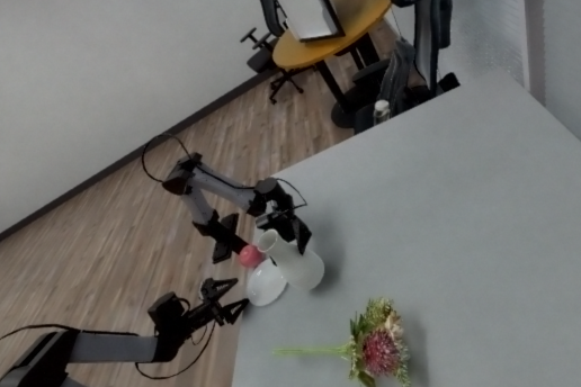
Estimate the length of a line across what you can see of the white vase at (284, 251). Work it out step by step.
Real span ≈ 19.2 cm
Edge pixels: (265, 232), (317, 283)
Span in pixels = √((317 − 265)² + (283 − 232)²) = 73 px
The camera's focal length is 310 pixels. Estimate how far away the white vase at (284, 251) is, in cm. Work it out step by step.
Depth = focal length × real span / span in pixels = 310 × 19.2 / 73 = 81.5 cm
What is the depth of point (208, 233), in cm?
111.0
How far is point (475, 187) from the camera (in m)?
0.808
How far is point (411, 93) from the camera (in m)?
1.358
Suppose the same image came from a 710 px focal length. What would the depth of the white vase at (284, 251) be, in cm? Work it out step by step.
Depth = focal length × real span / span in pixels = 710 × 19.2 / 73 = 186.7 cm
